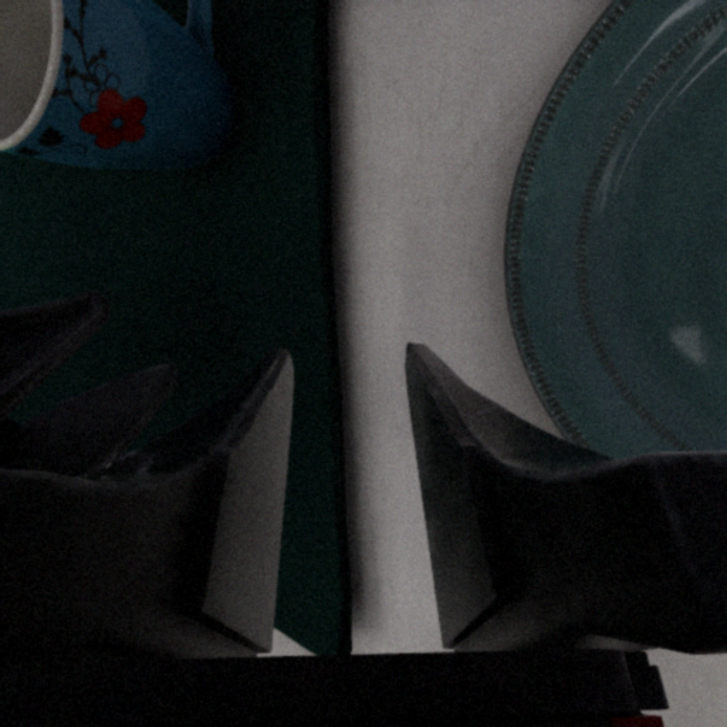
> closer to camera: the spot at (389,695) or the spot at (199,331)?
The spot at (389,695).
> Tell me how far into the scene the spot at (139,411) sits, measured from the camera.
22.4 cm.
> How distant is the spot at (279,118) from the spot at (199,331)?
12.4 cm.
